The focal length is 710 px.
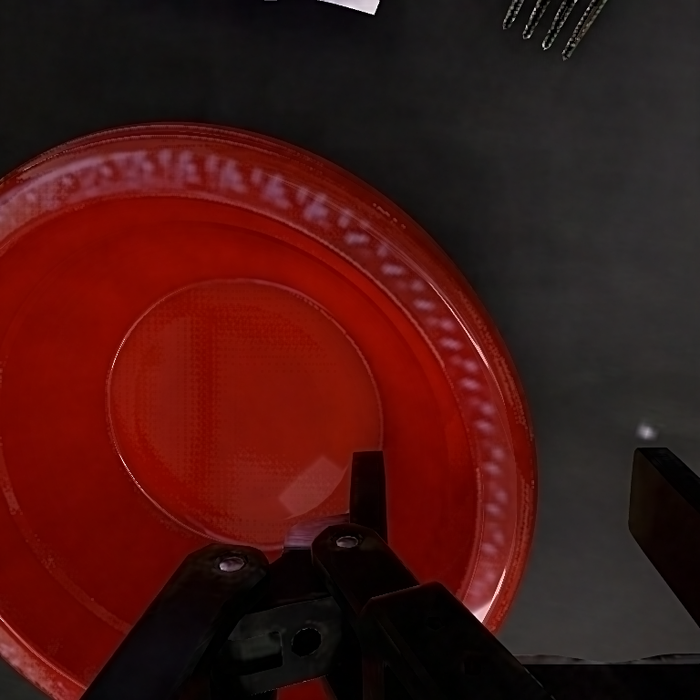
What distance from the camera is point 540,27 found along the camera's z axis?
7.57 inches

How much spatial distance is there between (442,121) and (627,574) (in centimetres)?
15.6

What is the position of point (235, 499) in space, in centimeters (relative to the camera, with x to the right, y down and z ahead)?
(-3.9, 5.1, 23.9)

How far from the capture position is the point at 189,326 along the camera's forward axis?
22.6 cm

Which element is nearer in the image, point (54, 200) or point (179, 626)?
point (179, 626)

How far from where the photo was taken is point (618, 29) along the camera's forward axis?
189mm

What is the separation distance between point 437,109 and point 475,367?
0.085 meters

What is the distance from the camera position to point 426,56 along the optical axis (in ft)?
0.653

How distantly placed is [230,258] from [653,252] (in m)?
0.122

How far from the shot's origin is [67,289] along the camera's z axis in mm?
201

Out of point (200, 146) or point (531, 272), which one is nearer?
point (200, 146)

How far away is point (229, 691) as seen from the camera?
11.4 cm

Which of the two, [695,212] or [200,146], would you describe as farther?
[695,212]

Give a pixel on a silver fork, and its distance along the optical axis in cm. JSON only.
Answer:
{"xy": [591, 12], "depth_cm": 17.5}

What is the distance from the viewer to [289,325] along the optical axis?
220mm

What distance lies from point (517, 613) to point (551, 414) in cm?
7.4

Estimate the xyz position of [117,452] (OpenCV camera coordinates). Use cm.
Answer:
(-8.0, 3.5, 24.2)

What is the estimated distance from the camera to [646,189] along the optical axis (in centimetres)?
19.9
